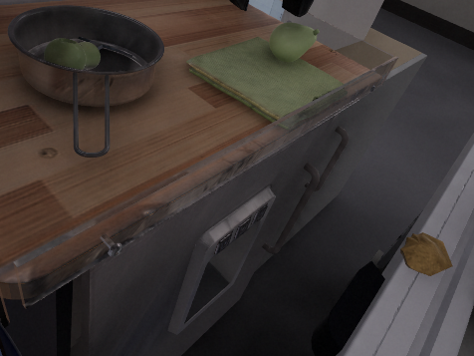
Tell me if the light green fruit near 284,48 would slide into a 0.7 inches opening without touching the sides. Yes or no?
No

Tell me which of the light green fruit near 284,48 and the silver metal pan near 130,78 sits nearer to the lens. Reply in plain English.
For the light green fruit near 284,48 versus the silver metal pan near 130,78, closer to the camera is the silver metal pan.

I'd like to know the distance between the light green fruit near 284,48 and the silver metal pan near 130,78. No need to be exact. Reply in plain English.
As the crow flies, the light green fruit near 284,48 to the silver metal pan near 130,78 is 6 inches.

